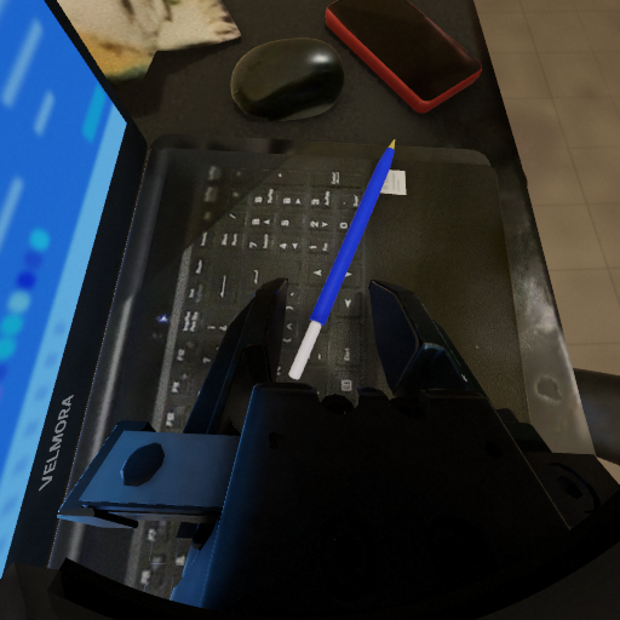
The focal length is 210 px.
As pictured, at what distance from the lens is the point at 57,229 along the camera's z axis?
91 millimetres

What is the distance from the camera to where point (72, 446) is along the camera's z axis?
0.347 feet

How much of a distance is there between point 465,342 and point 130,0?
36.9 centimetres

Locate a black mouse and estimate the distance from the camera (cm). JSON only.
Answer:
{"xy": [297, 63], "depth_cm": 16.8}

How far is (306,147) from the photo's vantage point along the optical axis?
163 millimetres

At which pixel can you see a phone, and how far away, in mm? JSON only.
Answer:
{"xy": [414, 40], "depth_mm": 197}

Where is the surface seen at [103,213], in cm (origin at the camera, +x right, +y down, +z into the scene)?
(-10.9, -5.1, 11.3)

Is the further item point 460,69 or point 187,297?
point 460,69

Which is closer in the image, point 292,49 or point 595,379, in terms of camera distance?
point 292,49

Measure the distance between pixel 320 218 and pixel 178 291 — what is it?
0.314 feet

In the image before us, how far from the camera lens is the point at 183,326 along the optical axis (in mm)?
120

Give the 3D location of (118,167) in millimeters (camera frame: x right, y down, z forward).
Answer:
(-108, -80, 120)

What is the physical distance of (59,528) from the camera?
95 millimetres

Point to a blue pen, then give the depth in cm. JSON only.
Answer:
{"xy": [299, 363], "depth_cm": 10.9}

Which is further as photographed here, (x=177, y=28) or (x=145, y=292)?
(x=177, y=28)

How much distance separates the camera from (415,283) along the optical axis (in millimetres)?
126

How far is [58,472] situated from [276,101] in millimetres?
275

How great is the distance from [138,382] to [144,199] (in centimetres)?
10.7

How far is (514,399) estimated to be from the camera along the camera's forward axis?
114mm

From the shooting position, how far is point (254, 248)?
129mm
